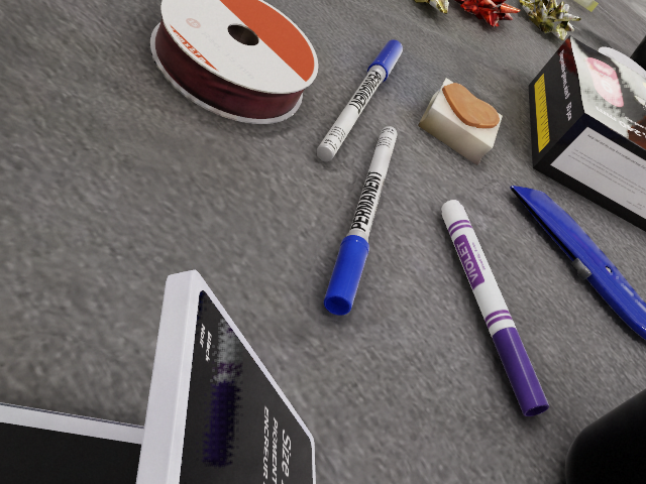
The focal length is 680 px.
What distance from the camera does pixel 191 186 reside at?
34.4 centimetres

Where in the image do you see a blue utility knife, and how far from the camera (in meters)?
(638, 313), 0.436 meters

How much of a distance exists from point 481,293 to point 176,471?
265mm

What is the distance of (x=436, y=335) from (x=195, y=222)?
5.46 inches

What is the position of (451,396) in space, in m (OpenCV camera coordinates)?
(0.064, 0.077, 0.337)

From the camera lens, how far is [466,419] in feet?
1.088

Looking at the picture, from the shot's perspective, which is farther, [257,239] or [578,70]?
[578,70]

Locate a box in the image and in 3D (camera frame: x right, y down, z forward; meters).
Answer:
(577, 134), at (0.185, -0.078, 0.492)

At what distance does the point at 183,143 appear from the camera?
0.361m

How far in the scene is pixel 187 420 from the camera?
15.3 cm

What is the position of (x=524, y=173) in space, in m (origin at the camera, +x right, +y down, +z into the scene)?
(0.151, -0.051, 0.509)

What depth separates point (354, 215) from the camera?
14.78 inches

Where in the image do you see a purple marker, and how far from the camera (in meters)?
(478,283), 0.383 meters

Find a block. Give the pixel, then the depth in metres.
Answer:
(442, 121), 0.471 metres

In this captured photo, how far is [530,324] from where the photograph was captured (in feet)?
1.315

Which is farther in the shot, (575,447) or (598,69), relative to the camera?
(598,69)

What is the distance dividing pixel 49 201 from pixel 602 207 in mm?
409

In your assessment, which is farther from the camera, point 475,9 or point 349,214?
point 475,9

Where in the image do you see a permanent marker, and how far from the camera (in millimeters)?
(335, 140), 404 millimeters

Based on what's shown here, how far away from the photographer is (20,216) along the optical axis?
288 millimetres

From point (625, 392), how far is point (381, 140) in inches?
8.32

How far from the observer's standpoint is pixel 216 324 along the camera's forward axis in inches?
7.22
